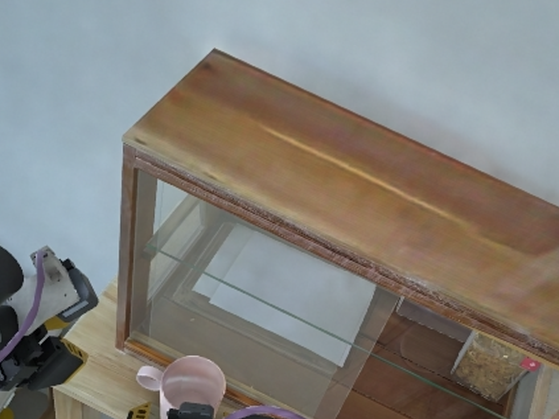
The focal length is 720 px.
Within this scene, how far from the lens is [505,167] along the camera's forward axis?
3.092 ft

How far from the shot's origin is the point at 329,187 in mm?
758

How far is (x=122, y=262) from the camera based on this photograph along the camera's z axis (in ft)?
2.95

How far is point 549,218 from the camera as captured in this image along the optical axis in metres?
0.79

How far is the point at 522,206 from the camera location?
2.608 ft

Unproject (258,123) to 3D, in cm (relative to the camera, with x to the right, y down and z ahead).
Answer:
(-2.2, -9.5, 80.4)

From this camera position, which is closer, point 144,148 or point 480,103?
point 144,148

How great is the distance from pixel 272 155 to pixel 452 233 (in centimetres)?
20.9

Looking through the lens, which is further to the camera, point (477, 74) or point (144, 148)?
point (477, 74)

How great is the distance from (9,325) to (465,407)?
0.66 m

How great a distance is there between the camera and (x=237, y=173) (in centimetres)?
74.6

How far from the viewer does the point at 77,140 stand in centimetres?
129.0

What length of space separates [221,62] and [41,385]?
1.351 ft

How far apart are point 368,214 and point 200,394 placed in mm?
424

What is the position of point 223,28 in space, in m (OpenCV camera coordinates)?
(-0.074, -0.247, 1.000)

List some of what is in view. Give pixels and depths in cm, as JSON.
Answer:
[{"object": "wooden display cabinet", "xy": [245, 132], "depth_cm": 79.0}, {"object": "glass sliding door", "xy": [350, 362], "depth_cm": 85.7}]

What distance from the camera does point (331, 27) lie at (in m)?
0.93
